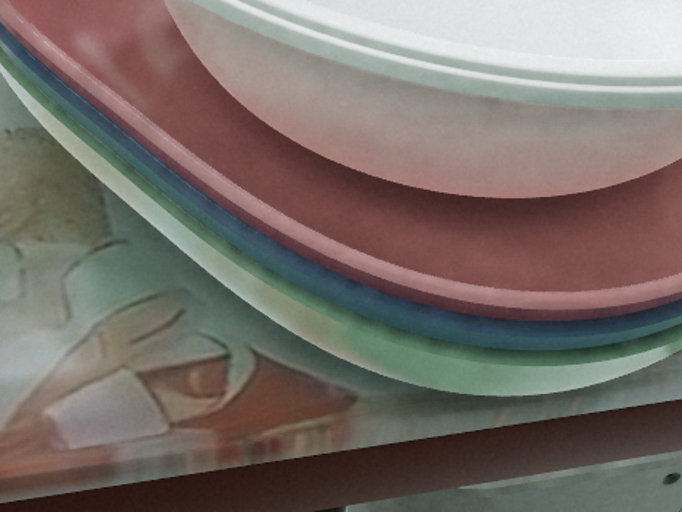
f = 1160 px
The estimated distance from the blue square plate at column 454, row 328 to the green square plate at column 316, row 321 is 19 millimetres.
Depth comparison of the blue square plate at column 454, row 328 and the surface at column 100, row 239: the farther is the surface at column 100, row 239.
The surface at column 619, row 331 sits 138 millimetres from the camera.
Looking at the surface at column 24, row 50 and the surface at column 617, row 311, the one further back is the surface at column 24, row 50.
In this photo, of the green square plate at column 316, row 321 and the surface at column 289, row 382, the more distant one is the surface at column 289, row 382.
